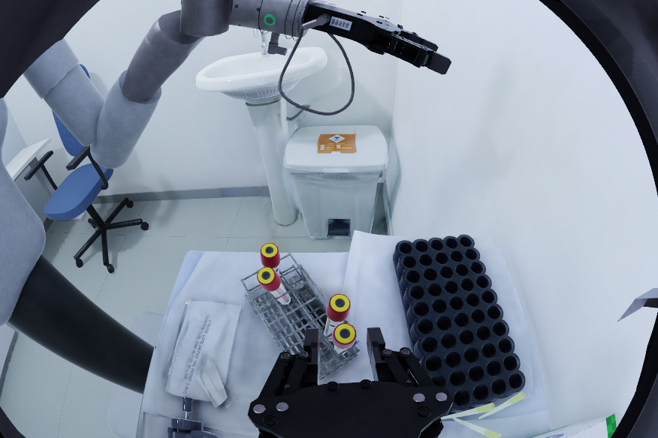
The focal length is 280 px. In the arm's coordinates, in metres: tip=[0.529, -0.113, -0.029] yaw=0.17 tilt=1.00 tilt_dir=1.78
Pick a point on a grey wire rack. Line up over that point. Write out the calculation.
Grey wire rack: pixel (318, 298)
Where the gripper would land: (343, 340)
Error right in the picture ≈ -0.023 m
Error up in the picture ≈ 0.064 m
Picture right, in the arm's axes = (cos(yaw), sin(yaw)) = (cos(0.17), sin(0.17)) = (0.986, 0.169)
Picture up, in the arm's axes = (-sin(yaw), cos(yaw)) = (-0.169, 0.986)
Move = error right × picture right + error up × picture up = -0.023 × (0.986, 0.169) + 0.064 × (-0.169, 0.986) = (-0.033, 0.059) m
Target = tip + move = (0.529, -0.113) + (-0.033, 0.059) = (0.496, -0.054) m
Distance to move = √((-0.033)² + 0.059²) = 0.068 m
Lined up already (within 0.02 m)? 0.068 ≥ 0.02, so no
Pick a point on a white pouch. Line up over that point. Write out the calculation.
White pouch: pixel (221, 346)
Where the gripper would land: (343, 340)
Error right in the picture ≈ -0.119 m
Error up in the picture ≈ 0.012 m (measured parallel to the ground, though from here the point appears below the landing spot)
Picture right, in the arm's axes = (cos(yaw), sin(yaw)) = (cos(0.17), sin(0.17)) = (0.986, 0.169)
Picture up, in the arm's axes = (-sin(yaw), cos(yaw)) = (-0.169, 0.986)
Move = error right × picture right + error up × picture up = -0.119 × (0.986, 0.169) + 0.012 × (-0.169, 0.986) = (-0.119, -0.008) m
Target = tip + move = (0.529, -0.113) + (-0.119, -0.008) = (0.410, -0.121) m
Distance to move = √((-0.119)² + (-0.008)²) = 0.119 m
Lined up already (within 0.02 m)? 0.119 ≥ 0.02, so no
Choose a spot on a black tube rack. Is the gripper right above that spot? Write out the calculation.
Black tube rack: pixel (459, 306)
Where the gripper would land: (343, 340)
Error right in the picture ≈ 0.115 m
Error up in the picture ≈ 0.042 m
Picture right, in the arm's axes = (cos(yaw), sin(yaw)) = (cos(0.17), sin(0.17)) = (0.986, 0.169)
Picture up, in the arm's axes = (-sin(yaw), cos(yaw)) = (-0.169, 0.986)
Move = error right × picture right + error up × picture up = 0.115 × (0.986, 0.169) + 0.042 × (-0.169, 0.986) = (0.106, 0.061) m
Target = tip + move = (0.529, -0.113) + (0.106, 0.061) = (0.635, -0.052) m
Distance to move = √(0.106² + 0.061²) = 0.122 m
Lined up (within 0.02 m)? 0.122 ≥ 0.02, so no
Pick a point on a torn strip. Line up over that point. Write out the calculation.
Torn strip: pixel (214, 382)
Where the gripper would land: (343, 340)
Error right in the picture ≈ -0.119 m
Error up in the picture ≈ -0.024 m
Picture right, in the arm's axes = (cos(yaw), sin(yaw)) = (cos(0.17), sin(0.17)) = (0.986, 0.169)
Picture up, in the arm's axes = (-sin(yaw), cos(yaw)) = (-0.169, 0.986)
Move = error right × picture right + error up × picture up = -0.119 × (0.986, 0.169) + (-0.024) × (-0.169, 0.986) = (-0.113, -0.044) m
Target = tip + move = (0.529, -0.113) + (-0.113, -0.044) = (0.416, -0.157) m
Distance to move = √((-0.113)² + (-0.044)²) = 0.121 m
Lined up already (within 0.02 m)? 0.121 ≥ 0.02, so no
